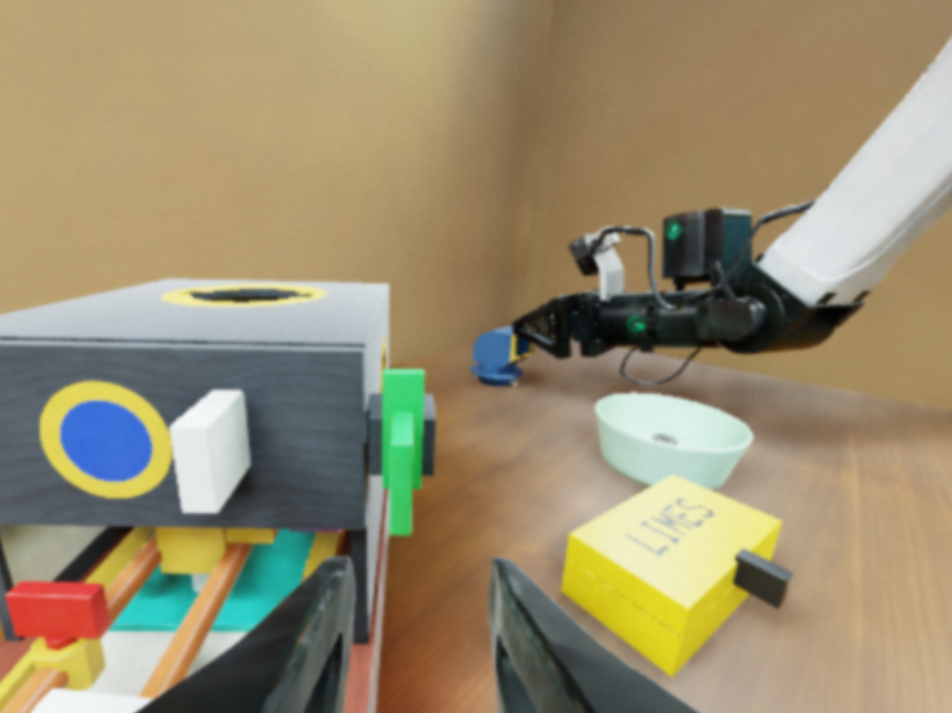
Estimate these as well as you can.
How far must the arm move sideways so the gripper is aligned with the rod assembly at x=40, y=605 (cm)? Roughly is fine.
10 centimeters left to line up with the rod assembly at x=40, y=605.
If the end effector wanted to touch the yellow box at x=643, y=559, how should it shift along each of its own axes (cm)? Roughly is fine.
Using the gripper's own axes, the move from the fingertips to the yellow box at x=643, y=559 is 12 centimeters right, 9 centimeters down and 12 centimeters forward.
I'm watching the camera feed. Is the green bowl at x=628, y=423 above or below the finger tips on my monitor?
In the shot, the green bowl at x=628, y=423 is above the finger tips.
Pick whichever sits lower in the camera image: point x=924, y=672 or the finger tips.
Point x=924, y=672 is lower in the camera image.
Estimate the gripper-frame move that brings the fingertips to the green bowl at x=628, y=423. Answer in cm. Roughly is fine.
The hand-frame displacement from the fingertips to the green bowl at x=628, y=423 is 21 centimeters right, 11 centimeters down and 34 centimeters forward.
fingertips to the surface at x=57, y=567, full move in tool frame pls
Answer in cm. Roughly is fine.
The hand-frame displacement from the fingertips to the surface at x=57, y=567 is 15 centimeters left, 6 centimeters down and 8 centimeters forward.
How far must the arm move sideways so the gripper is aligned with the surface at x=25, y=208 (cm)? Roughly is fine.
30 centimeters left to line up with the surface at x=25, y=208.
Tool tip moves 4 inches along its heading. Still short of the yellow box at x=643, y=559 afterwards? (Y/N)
Y
